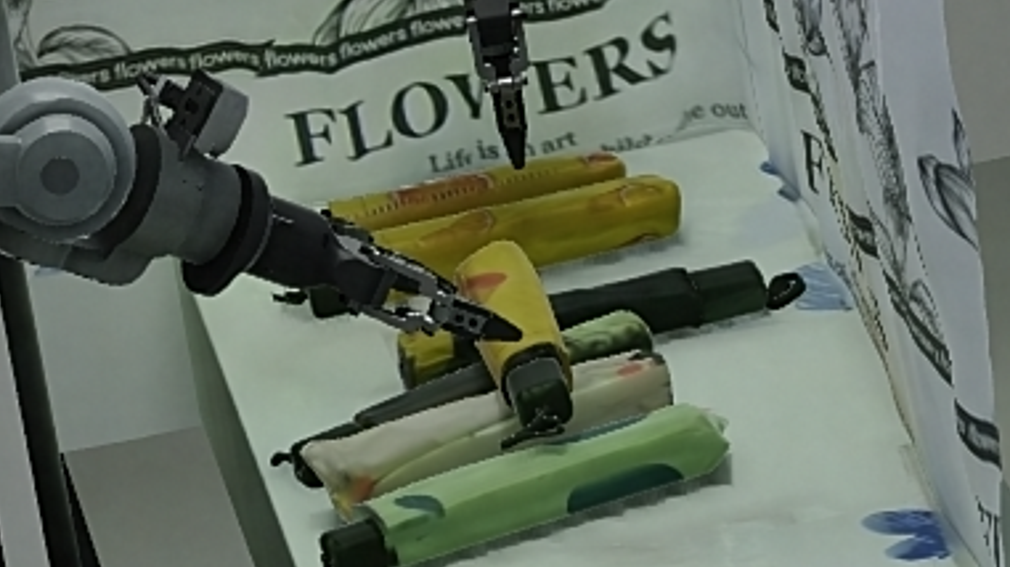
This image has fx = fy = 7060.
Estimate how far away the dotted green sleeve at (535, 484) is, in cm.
468.7
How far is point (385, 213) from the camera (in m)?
4.920
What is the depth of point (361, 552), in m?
4.431
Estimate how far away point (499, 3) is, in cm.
475.5
